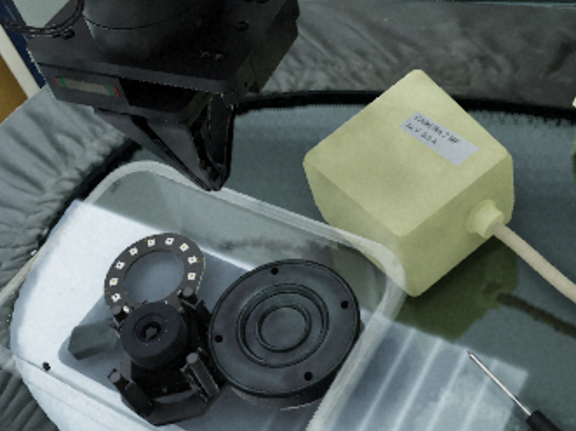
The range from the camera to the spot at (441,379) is 37.4 cm.
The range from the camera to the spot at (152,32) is 30.8 cm.
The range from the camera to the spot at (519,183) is 43.2 cm.
